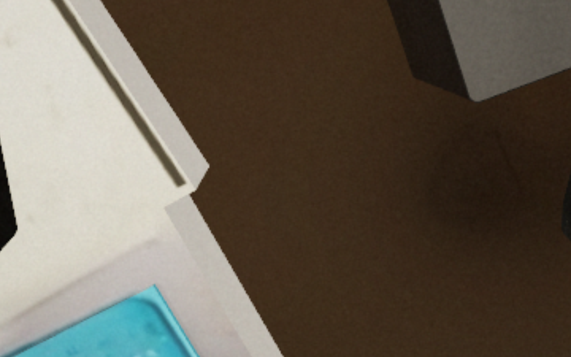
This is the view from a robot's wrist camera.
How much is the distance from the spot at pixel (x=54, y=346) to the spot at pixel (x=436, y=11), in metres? 0.511
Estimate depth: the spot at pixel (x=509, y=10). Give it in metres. 0.549
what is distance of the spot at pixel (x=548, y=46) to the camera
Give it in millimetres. 559
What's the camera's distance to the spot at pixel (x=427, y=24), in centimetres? 62.2
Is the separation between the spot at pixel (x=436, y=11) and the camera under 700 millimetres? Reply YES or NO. YES.
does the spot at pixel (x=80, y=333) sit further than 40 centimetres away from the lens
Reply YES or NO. NO.
